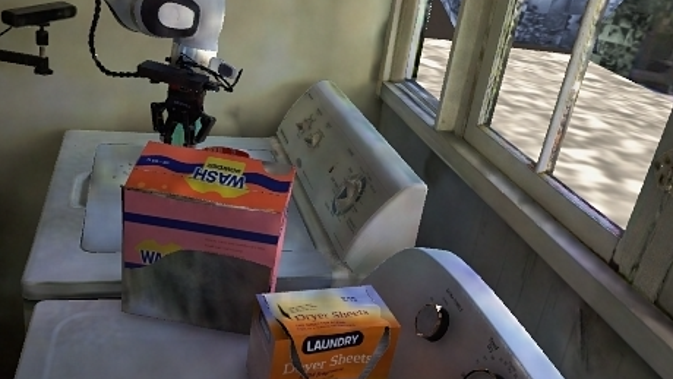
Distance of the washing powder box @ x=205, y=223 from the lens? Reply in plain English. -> Close to 2.9 feet.
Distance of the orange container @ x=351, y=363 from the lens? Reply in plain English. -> Close to 2.8 feet.
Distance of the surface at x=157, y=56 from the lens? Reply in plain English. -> Close to 5.4 feet.
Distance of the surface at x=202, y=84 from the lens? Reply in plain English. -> Close to 3.8 feet.
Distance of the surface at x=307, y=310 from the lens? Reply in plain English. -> Close to 2.7 feet.
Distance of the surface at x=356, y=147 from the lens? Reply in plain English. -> Close to 4.4 feet.
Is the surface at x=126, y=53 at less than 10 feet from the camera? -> yes
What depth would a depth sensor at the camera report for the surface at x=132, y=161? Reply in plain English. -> About 4.8 feet from the camera.
